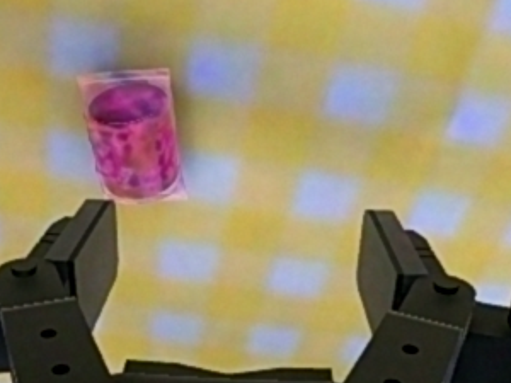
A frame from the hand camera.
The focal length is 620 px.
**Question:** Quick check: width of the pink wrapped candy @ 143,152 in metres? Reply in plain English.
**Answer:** 0.032 m or so.

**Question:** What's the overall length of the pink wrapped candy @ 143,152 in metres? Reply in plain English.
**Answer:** Around 0.052 m, longest side.

